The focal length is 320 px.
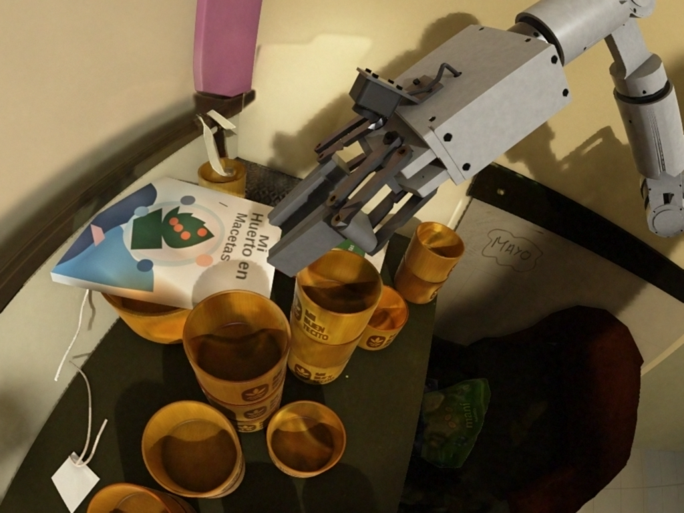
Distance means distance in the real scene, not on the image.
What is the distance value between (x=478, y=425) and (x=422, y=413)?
13.7cm

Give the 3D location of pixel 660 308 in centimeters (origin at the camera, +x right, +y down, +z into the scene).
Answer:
(82.6, 13.4, 53.5)

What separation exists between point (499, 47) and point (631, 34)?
185mm

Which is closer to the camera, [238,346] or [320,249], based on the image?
[320,249]

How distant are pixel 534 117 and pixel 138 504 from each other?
431 millimetres

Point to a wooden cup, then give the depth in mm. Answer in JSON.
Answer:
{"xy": [296, 430], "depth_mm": 342}

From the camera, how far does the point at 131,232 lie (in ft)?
1.122

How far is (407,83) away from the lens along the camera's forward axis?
19.0 centimetres

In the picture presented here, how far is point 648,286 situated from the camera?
0.518 metres

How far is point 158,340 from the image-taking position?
36.9 cm

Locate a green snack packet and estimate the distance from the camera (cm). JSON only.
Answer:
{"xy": [449, 441], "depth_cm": 57.1}

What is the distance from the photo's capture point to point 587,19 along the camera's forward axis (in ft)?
0.397

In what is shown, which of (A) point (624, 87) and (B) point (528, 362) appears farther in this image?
(B) point (528, 362)

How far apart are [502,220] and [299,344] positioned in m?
0.450

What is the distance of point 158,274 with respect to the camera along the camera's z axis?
32.4cm

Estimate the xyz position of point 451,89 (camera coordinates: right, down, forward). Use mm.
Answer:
(60, -91, 154)

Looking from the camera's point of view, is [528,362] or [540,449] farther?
[528,362]

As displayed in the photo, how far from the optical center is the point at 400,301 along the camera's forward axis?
46.5cm

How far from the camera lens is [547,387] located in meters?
0.688
